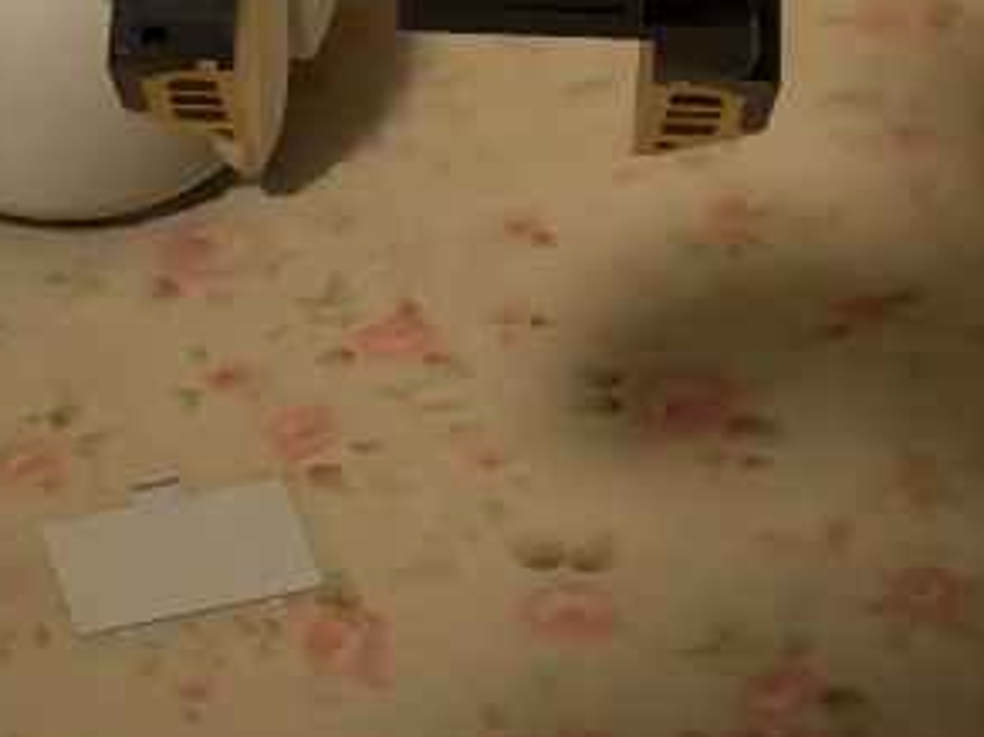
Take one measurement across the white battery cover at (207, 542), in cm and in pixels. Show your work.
True size ≈ 5.6 cm
Endpoints: (54, 573), (300, 524)
Size in the image = √((300 − 54)² + (573 − 524)²) = 251 px
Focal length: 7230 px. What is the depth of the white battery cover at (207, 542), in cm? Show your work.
Depth = focal length × true size / size in the image = 7230 × 5.6 / 251 = 161.3 cm
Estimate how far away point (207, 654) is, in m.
1.580
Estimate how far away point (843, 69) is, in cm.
173.7
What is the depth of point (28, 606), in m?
1.591
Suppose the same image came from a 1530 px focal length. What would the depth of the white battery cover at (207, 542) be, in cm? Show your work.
Depth = focal length × true size / size in the image = 1530 × 5.6 / 251 = 34.1 cm
